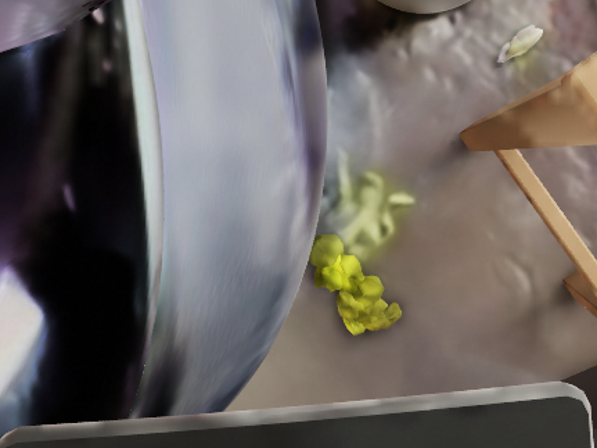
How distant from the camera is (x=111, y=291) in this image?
0.392 m

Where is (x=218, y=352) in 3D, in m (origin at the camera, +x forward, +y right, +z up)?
(0.448, -0.045, -0.071)

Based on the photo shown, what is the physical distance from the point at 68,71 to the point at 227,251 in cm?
12.9

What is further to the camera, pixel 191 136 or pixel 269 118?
pixel 269 118

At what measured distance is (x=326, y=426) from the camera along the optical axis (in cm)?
9.7

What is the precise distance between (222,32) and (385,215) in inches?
31.98

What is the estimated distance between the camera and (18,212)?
38.2 cm

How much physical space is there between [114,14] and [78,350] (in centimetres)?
16.4

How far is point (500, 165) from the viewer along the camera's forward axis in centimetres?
118.7

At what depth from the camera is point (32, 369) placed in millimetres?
402

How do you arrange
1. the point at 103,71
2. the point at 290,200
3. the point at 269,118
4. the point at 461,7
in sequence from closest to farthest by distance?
the point at 103,71, the point at 269,118, the point at 290,200, the point at 461,7

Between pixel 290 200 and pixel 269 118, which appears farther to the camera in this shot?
pixel 290 200

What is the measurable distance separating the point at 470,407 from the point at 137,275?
307 mm

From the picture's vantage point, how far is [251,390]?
4.169 feet

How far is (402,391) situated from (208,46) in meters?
0.913

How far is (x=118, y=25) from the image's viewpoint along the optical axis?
0.373 metres

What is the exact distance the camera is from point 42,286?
400 mm

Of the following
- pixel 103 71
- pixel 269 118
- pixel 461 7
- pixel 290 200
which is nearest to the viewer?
pixel 103 71

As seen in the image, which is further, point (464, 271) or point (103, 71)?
point (464, 271)

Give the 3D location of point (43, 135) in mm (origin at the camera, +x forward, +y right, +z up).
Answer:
(377, -122, 42)

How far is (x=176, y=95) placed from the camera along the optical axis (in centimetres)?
39.0

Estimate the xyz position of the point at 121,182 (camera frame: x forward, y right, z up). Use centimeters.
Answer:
(38.3, -8.5, 2.0)

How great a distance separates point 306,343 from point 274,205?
79.4 cm
